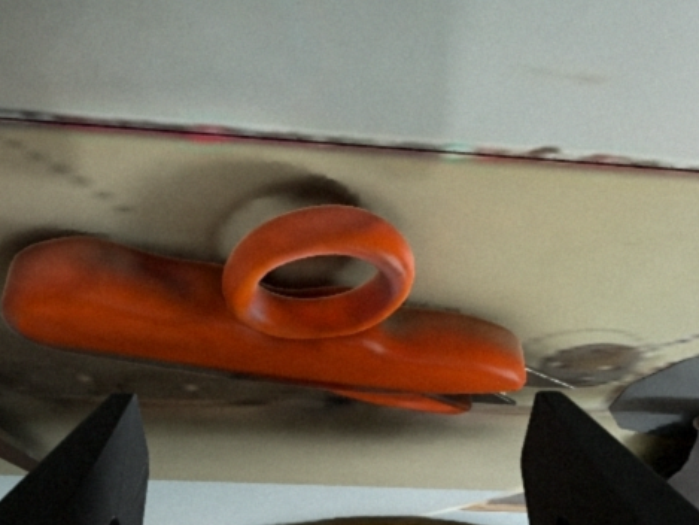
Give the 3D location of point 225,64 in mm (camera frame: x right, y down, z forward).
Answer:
(-16, -26, 100)

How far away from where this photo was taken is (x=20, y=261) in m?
0.13

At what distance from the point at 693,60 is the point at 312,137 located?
5.3 cm

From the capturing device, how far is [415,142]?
11.4cm

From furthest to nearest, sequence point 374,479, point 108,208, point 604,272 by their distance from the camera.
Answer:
point 374,479 → point 604,272 → point 108,208

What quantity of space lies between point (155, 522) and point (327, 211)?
0.790 feet

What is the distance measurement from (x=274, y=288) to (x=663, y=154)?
0.237 ft

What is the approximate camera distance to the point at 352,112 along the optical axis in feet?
0.35

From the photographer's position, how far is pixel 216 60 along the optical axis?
99 mm

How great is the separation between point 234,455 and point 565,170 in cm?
15.5

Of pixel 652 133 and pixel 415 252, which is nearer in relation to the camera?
pixel 652 133

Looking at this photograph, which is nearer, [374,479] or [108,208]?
[108,208]

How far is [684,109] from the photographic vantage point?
0.11 meters

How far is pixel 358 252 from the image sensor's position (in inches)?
4.59

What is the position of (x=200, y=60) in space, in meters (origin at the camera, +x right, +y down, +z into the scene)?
(-0.020, -0.027, 0.099)

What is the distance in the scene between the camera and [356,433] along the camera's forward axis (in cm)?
21.9

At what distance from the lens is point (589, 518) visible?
0.253 ft
